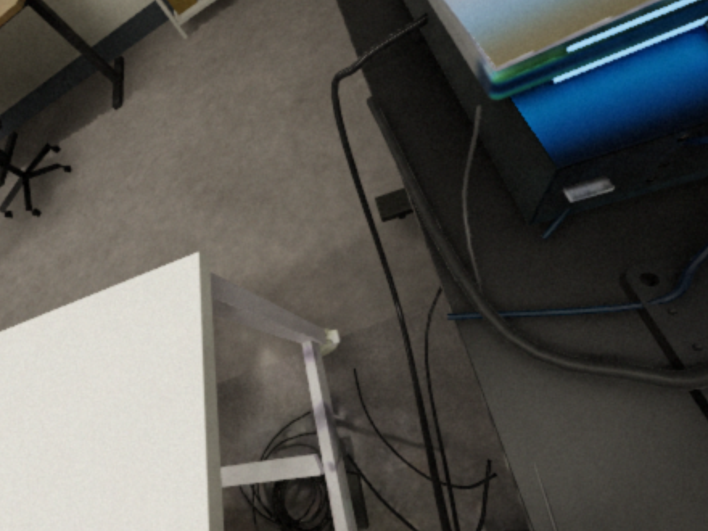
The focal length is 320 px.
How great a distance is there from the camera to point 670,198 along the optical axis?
0.323 meters

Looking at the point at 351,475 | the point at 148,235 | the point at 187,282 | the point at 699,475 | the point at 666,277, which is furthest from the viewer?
the point at 148,235

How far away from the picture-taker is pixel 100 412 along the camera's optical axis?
37.2cm

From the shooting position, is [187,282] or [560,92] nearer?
[560,92]

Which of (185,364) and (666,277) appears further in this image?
(185,364)

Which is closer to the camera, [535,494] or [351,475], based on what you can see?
[535,494]

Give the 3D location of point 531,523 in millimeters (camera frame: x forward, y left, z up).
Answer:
(270, -116, -181)

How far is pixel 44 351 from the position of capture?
16.85 inches

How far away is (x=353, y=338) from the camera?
3.568 ft

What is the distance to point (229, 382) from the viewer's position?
1.123 metres

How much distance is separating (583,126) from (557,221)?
0.089 m

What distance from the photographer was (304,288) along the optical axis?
46.52 inches

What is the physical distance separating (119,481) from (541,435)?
17.07 inches

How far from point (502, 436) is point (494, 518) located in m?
0.782

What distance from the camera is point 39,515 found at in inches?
13.55

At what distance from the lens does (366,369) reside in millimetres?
1049

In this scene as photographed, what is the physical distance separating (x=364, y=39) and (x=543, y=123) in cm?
35.0

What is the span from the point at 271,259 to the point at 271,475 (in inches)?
28.46

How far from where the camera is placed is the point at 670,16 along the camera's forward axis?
247 millimetres

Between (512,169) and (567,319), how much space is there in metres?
0.138

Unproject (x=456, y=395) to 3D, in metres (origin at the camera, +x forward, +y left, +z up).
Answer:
(0.983, -0.249, -0.351)

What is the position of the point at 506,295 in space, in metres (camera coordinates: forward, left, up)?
(0.322, -0.125, -0.024)

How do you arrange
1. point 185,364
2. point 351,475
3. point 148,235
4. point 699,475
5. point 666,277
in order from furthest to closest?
point 148,235
point 351,475
point 185,364
point 666,277
point 699,475
